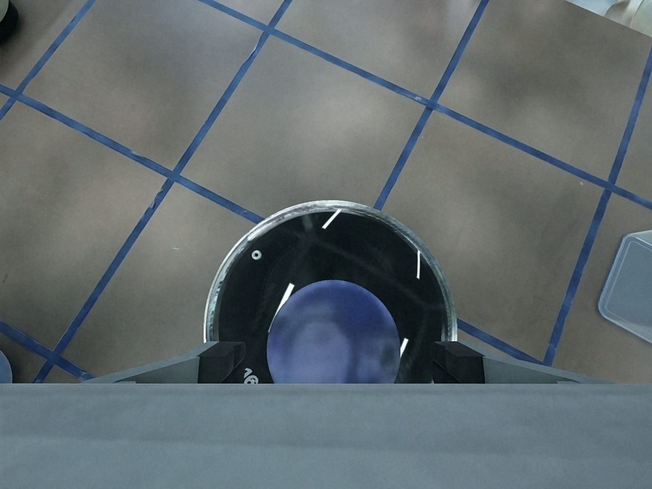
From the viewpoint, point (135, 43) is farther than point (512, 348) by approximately 4.5 cm.
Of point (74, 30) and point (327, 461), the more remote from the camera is point (74, 30).
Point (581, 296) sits 22.5 cm from the camera.
